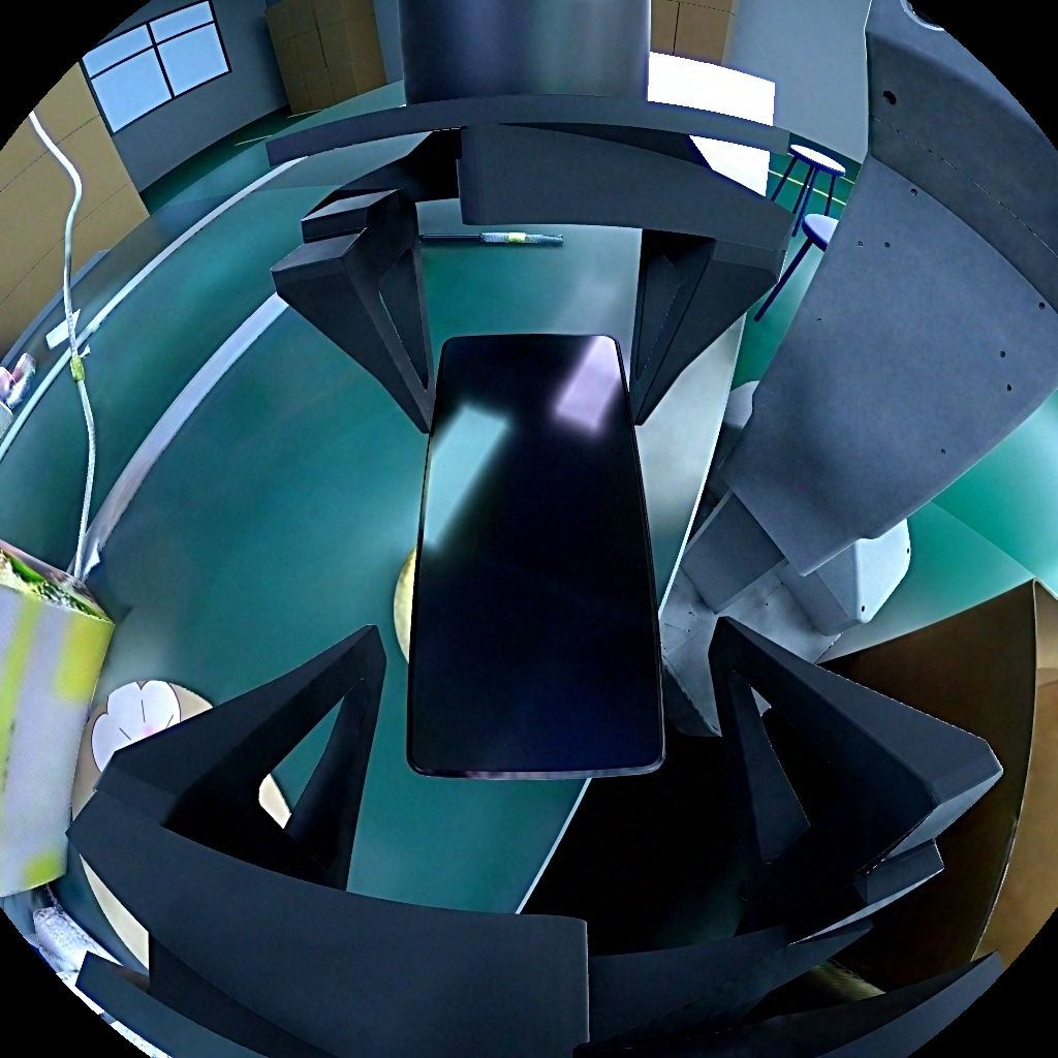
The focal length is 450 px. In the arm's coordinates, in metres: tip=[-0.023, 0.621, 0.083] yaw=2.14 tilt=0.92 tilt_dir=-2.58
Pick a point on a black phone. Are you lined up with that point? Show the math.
Black phone: pixel (549, 573)
Going straight down, the gripper lands at: (546, 647)
Gap right in the image ≈ 0.000 m
Gap up in the image ≈ 0.021 m
Image right, in the arm's axes = (cos(yaw), sin(yaw)) = (cos(2.14), sin(2.14)) = (-0.539, 0.842)
Image up, in the arm's axes = (-sin(yaw), cos(yaw)) = (-0.842, -0.539)
Move = gap right × image right + gap up × image up = 0.000 × (-0.539, 0.842) + 0.021 × (-0.842, -0.539) = (-0.018, -0.011) m
New position = tip + move = (-0.023, 0.621) + (-0.018, -0.011) = (-0.041, 0.610) m
Distance to move = √((-0.018)² + (-0.011)²) = 0.021 m
Lined up (within 0.02 m)? 0.021 ≥ 0.02, so no
